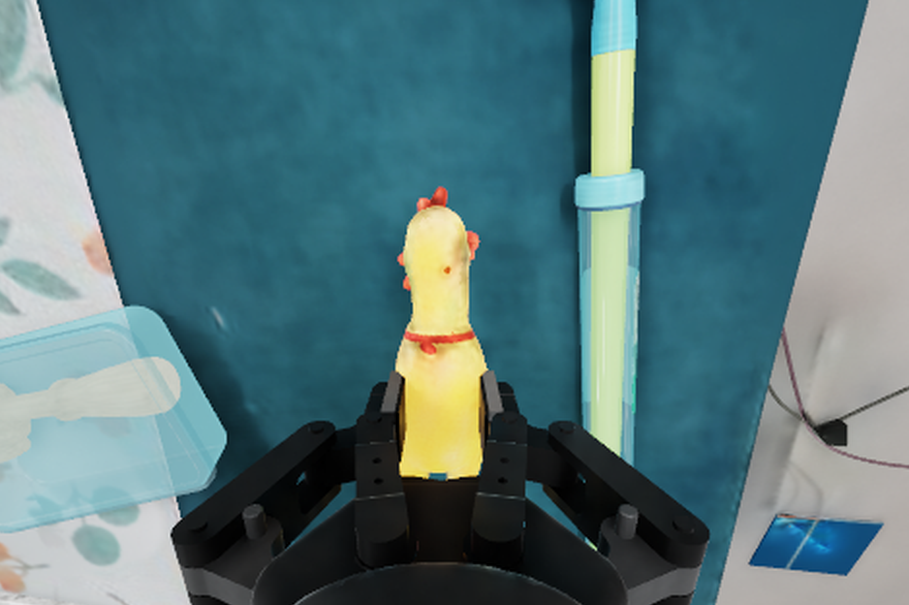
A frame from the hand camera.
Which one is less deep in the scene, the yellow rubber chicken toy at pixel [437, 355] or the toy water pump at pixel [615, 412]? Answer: the yellow rubber chicken toy
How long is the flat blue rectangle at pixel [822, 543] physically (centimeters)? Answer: 26.4 cm
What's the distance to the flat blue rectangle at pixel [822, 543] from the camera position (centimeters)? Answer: 120.2 cm
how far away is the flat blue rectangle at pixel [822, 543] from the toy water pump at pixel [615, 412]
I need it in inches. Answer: 52.9 in
